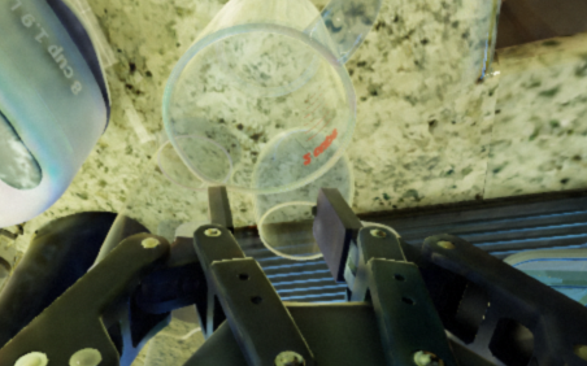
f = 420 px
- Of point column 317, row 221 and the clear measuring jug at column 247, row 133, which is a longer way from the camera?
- the clear measuring jug at column 247, row 133
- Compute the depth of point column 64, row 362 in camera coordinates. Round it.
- approx. 7 centimetres
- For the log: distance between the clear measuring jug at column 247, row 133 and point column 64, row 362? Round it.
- approx. 27 centimetres
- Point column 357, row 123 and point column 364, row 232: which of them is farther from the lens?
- point column 357, row 123
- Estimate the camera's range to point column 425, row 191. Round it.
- approx. 44 centimetres
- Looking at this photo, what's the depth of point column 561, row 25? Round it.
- approx. 44 centimetres
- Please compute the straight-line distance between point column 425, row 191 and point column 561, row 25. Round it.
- approx. 19 centimetres
